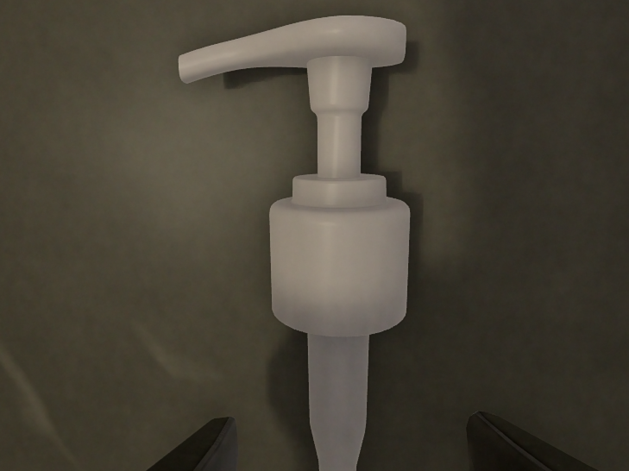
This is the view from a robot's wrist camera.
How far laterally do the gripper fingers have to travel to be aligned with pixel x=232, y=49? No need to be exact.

That's 1 inch left.

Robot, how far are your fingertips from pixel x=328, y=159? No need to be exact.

My estimate: 2 inches.

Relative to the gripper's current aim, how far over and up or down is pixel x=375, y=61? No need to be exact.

Shift it 0 inches right and 3 inches up.

